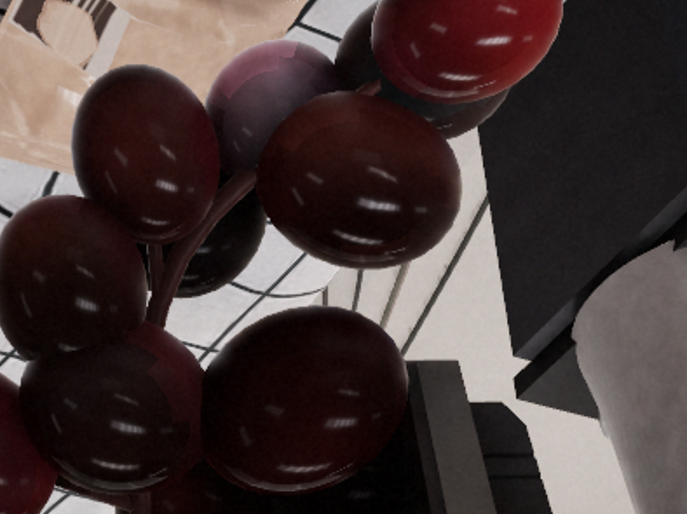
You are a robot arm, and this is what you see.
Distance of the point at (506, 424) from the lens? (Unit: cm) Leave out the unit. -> 18.2
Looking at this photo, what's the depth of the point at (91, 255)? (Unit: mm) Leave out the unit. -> 166
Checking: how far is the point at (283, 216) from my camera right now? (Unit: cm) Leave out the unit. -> 17.9
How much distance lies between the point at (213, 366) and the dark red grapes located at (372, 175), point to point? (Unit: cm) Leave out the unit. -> 2.8
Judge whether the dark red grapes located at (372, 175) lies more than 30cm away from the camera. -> No.
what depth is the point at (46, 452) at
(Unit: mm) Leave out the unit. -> 171
